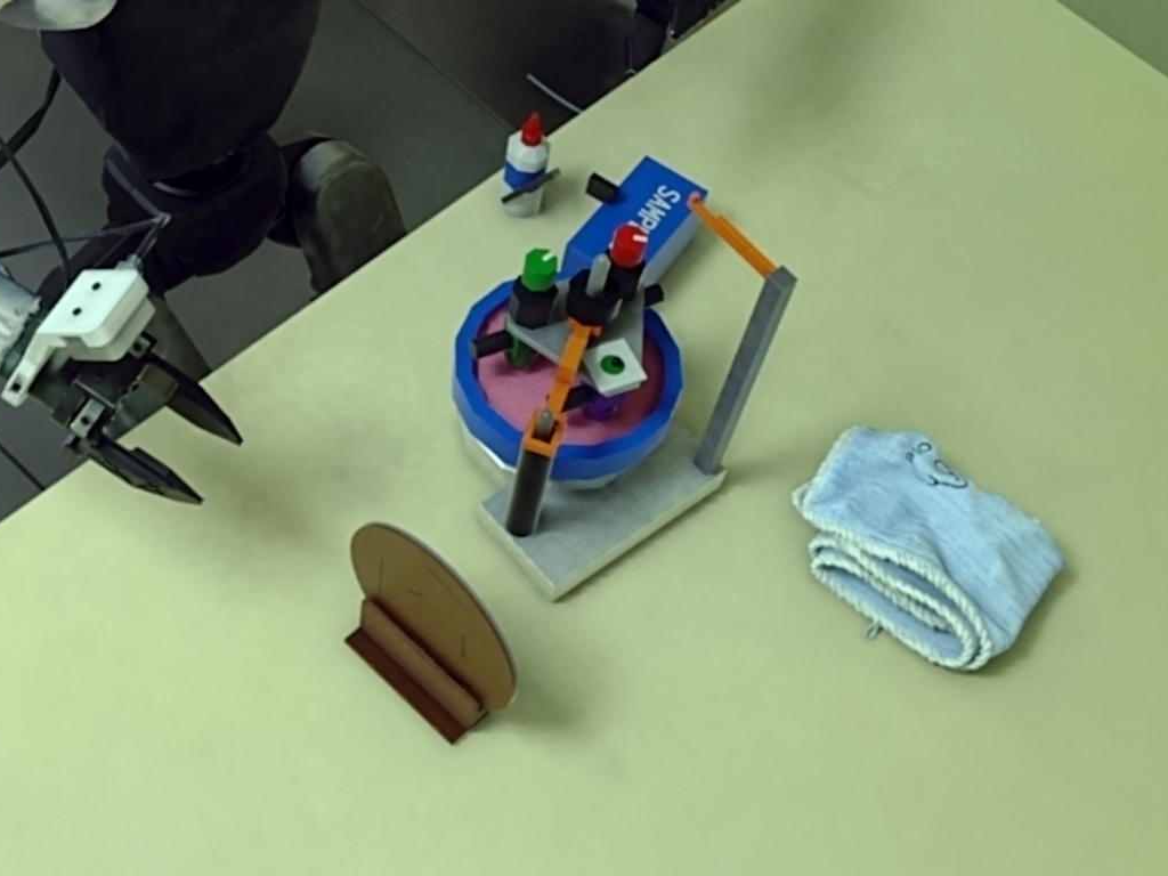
Q: How far away does the rack sit from the point where this was shot (mm)? Just the number.
A: 1112
Q: How far away does the bottle sit from the point where this was shot (mm)? Just the number.
A: 1291
Q: How far away does the blue folded towel sit from the point where this was shot (mm)? Just the number.
A: 1194
